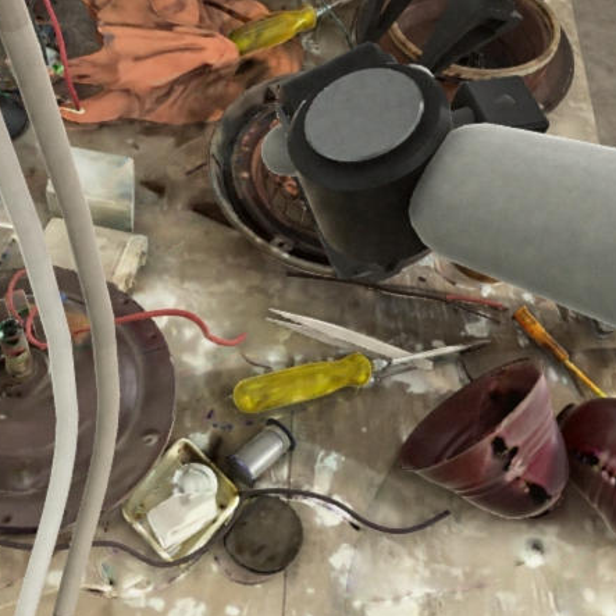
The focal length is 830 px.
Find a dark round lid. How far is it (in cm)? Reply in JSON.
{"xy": [267, 549], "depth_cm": 54.1}
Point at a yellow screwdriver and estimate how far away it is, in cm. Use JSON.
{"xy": [260, 394], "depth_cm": 57.4}
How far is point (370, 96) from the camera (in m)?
0.32
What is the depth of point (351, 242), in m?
0.35
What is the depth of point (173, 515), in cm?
52.7
